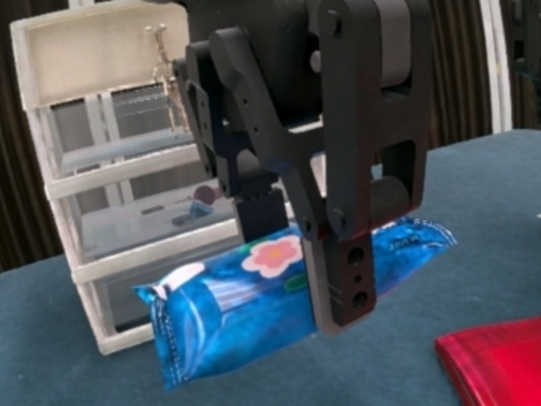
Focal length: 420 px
Distance between the keys located at (170, 92) and the blue wet wipes pack located at (221, 313) please
about 19.0 centimetres

How much farther into the scene does the keys located at (170, 92) lie than the point at (127, 393)?
about 3.6 centimetres

How far is the blue wet wipes pack located at (221, 313) from me, looking through this camera?
about 13.0 centimetres

Estimate depth: the point at (409, 377).
about 22.3 centimetres

Estimate the distance from the camera to the point at (359, 70).
about 8.2 centimetres

